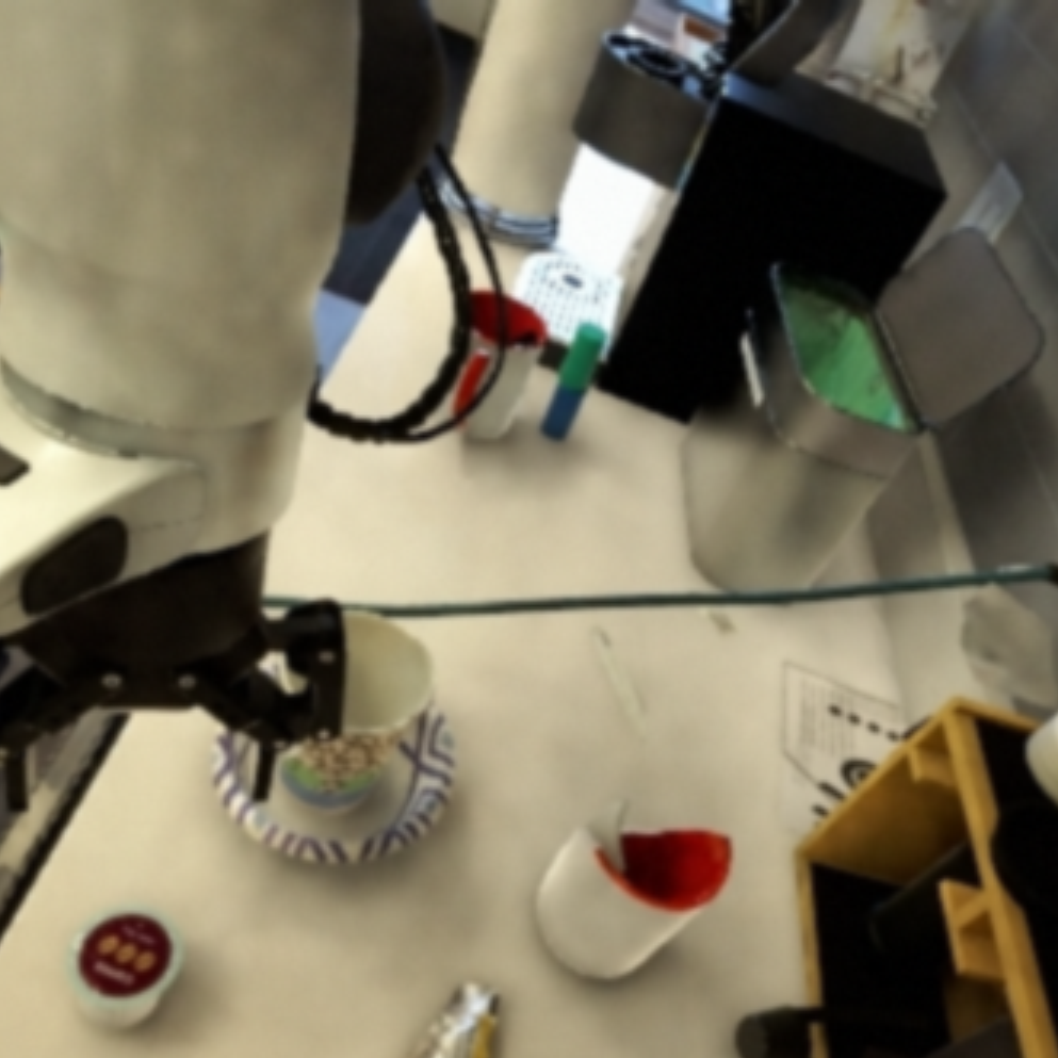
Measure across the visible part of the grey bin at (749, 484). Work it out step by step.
Real span ~ 37.3 cm
Edge pixels: (687, 528), (984, 236)
Span in pixels = sqrt((984 - 687)**2 + (528 - 236)**2) = 417 px
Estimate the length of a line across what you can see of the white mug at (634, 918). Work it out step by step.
Real span ~ 8.2 cm
Edge pixels: (634, 828), (634, 968)
Span in pixels = 968 - 828 = 140 px
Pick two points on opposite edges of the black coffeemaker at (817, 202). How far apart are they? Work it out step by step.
Real span ~ 31.4 cm
Edge pixels: (652, 217), (948, 191)
Span in pixels = sqrt((948 - 652)**2 + (217 - 191)**2) = 297 px
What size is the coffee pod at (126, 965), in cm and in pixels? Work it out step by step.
Real span ~ 5.1 cm
Edge pixels: (84, 923), (157, 996)
Span in pixels = sqrt((157 - 84)**2 + (996 - 923)**2) = 103 px
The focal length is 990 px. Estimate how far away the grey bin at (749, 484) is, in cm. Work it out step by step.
Depth = focal length * real span / span in pixels = 990 * 37.3 / 417 = 88.6 cm
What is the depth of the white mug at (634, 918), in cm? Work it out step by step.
Depth = focal length * real span / span in pixels = 990 * 8.2 / 140 = 58.0 cm
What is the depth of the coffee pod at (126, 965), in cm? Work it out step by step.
Depth = focal length * real span / span in pixels = 990 * 5.1 / 103 = 49.0 cm
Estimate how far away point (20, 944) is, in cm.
50.6
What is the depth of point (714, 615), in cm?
88.4
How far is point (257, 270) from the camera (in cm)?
24.8
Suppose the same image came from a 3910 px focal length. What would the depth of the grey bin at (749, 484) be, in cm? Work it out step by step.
Depth = focal length * real span / span in pixels = 3910 * 37.3 / 417 = 349.7 cm
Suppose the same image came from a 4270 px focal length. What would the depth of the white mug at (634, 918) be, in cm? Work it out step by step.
Depth = focal length * real span / span in pixels = 4270 * 8.2 / 140 = 250.1 cm
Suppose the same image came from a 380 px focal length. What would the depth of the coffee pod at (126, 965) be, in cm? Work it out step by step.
Depth = focal length * real span / span in pixels = 380 * 5.1 / 103 = 18.8 cm
